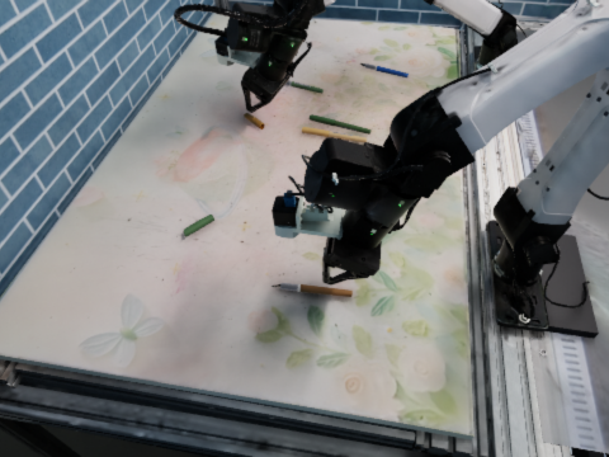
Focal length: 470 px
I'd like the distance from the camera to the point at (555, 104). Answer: 1.024 m
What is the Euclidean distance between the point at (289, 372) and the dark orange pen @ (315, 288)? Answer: 0.133 m
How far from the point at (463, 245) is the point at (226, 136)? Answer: 0.531 m
